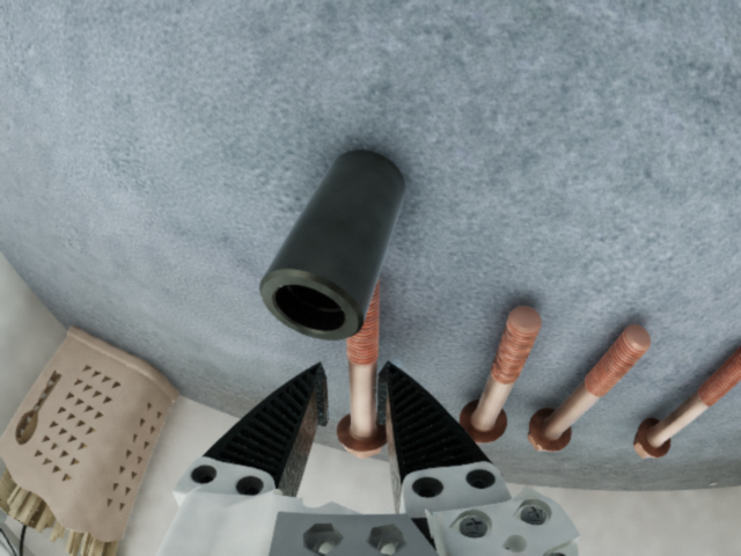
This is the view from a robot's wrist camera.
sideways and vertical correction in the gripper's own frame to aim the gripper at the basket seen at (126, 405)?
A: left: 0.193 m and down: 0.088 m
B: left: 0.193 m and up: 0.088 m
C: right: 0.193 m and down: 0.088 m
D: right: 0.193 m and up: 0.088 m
A
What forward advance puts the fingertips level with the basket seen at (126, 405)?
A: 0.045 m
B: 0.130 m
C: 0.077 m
C
